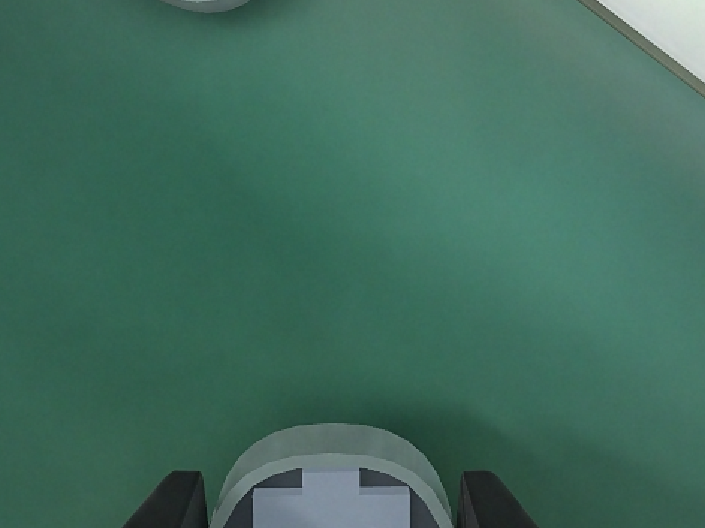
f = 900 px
- From this vantage point, how far off is pixel (138, 518)? [centimetres]
= 7.4
- Report the depth value at pixel (371, 439). [centimetres]
= 9.0
- Between pixel (385, 506) and pixel (336, 470), what's the distance? [centimetres]
= 0.6
- what depth is pixel (303, 492) at
[centimetres]
= 8.9
- In this photo, does pixel (353, 434) lie less than 7 centimetres from the point the shot was taken from? Return a boolean.
= false
- Not the pixel distance, the real one: how far is pixel (353, 434) from pixel (138, 518)? [centimetres]
= 2.4
- How far is pixel (303, 492) to pixel (246, 504)? [centimetres]
= 0.6
- What's the depth of pixel (385, 506) in this frame? [centimetres]
= 8.9
